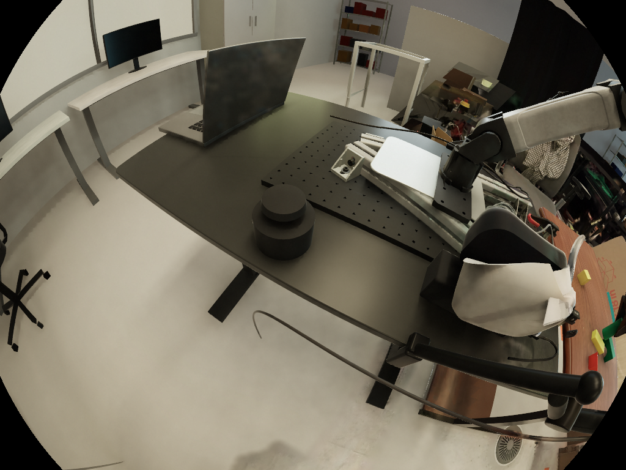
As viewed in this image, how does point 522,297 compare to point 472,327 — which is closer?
point 522,297

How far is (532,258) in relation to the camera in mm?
178

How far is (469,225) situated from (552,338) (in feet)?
0.959

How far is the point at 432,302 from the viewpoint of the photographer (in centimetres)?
28.6

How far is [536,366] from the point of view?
0.216 meters

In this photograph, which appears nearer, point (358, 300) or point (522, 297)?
point (522, 297)

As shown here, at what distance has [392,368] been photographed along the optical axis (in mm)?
847

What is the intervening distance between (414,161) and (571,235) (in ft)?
2.153

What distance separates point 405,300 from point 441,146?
52.7 centimetres

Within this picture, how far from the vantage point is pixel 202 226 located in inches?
12.83

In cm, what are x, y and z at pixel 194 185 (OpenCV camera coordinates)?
(-21.1, -8.8, 37.9)

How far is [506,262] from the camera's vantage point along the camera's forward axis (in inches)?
8.08

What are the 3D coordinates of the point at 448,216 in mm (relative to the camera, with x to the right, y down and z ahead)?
(208, -29, 322)

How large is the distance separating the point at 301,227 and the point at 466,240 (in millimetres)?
198

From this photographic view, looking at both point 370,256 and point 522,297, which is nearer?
point 522,297

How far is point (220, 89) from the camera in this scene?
0.370 meters

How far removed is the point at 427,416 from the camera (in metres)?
0.691
